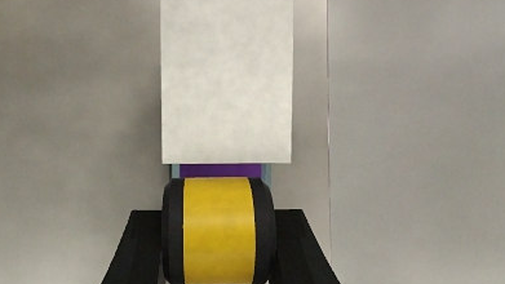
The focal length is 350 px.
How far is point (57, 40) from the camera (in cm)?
24.2
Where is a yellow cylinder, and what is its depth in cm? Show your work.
Pixel: (196, 222)
Edges: (161, 231), (276, 231)
Apparent span = 276 − 161 = 115 px
Actual span ≈ 3.6 cm
Depth = focal length × actual span ÷ apparent span = 350 × 3.6 ÷ 115 = 11.0 cm
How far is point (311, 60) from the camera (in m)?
0.243
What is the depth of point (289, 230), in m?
0.115
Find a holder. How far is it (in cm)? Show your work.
Pixel: (203, 57)
Edges: (161, 86), (291, 86)
Apparent span = 291 − 161 = 130 px
Actual span ≈ 4.4 cm
Depth = focal length × actual span ÷ apparent span = 350 × 4.4 ÷ 130 = 11.8 cm
